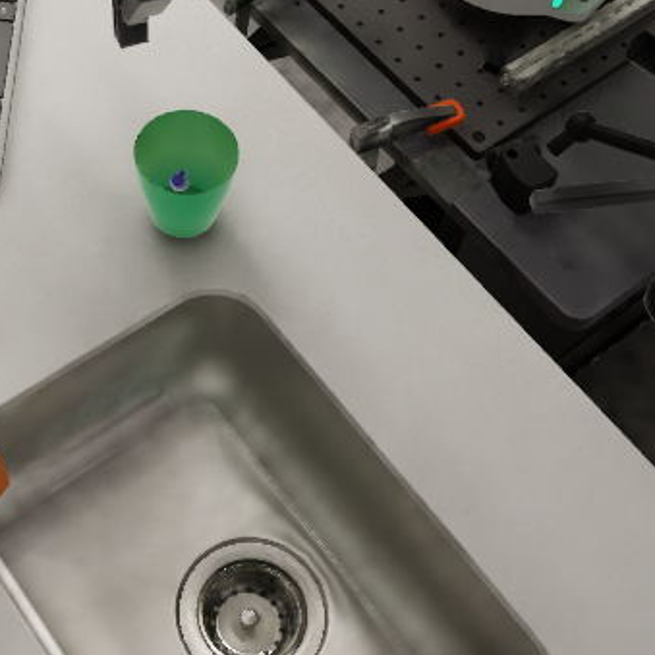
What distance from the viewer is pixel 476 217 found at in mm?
1093

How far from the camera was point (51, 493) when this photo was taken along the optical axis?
41.68 inches

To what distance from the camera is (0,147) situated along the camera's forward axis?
1021mm

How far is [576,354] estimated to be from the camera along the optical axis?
1.86m

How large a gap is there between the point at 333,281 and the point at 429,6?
1.045 ft

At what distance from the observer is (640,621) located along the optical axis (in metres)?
0.91

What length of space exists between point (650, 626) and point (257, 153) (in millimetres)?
449

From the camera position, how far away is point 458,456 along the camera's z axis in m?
0.95

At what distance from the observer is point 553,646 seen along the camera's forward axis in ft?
2.95

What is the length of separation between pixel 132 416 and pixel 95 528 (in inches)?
3.84

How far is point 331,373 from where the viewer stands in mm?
972

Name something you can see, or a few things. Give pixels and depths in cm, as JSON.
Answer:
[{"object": "sink strainer", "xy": [259, 598], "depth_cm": 107.4}, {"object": "green cup", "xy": [170, 142], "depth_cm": 99.5}]

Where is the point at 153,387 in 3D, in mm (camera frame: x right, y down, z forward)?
(-144, 50, 1096)

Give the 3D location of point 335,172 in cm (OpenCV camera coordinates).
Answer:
(0.6, -12.4, 105.8)
